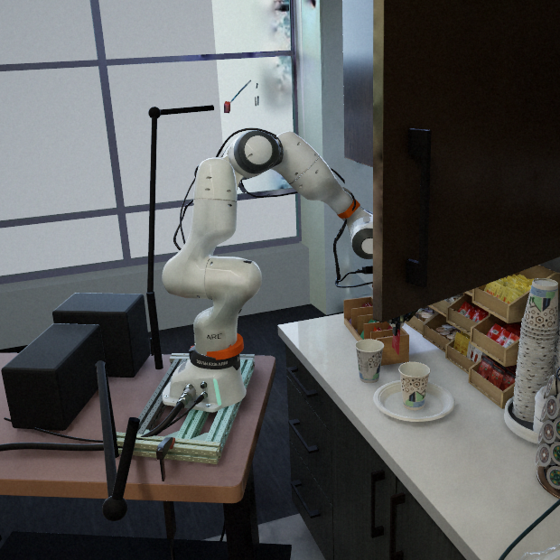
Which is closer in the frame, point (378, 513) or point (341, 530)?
point (378, 513)

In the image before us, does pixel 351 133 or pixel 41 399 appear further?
pixel 351 133

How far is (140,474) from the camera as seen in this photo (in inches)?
59.81

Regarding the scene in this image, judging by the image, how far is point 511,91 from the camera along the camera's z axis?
97.2 centimetres

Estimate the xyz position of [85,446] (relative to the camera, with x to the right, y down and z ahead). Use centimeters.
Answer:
(-47.3, 40.5, 158.3)

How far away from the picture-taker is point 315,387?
218.3cm

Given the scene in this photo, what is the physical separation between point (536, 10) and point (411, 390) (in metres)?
1.10

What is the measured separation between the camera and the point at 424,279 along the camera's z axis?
0.91m

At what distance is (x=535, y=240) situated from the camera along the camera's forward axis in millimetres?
1109

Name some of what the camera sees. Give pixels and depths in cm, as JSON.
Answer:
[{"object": "white plate", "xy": [383, 400], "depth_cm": 188.1}, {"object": "cabinet drawer", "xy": [319, 446], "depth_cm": 224.3}]

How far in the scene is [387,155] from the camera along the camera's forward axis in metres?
0.86

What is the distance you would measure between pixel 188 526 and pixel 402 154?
2.23 m

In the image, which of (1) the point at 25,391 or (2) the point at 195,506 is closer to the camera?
(1) the point at 25,391

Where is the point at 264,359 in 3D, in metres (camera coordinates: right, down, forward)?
(-0.050, 0.249, 2.050)

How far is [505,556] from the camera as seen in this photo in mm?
1276

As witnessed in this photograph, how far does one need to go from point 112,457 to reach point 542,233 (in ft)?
2.78

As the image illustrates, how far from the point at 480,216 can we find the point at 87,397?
1.24 meters

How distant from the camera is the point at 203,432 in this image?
1.68 meters
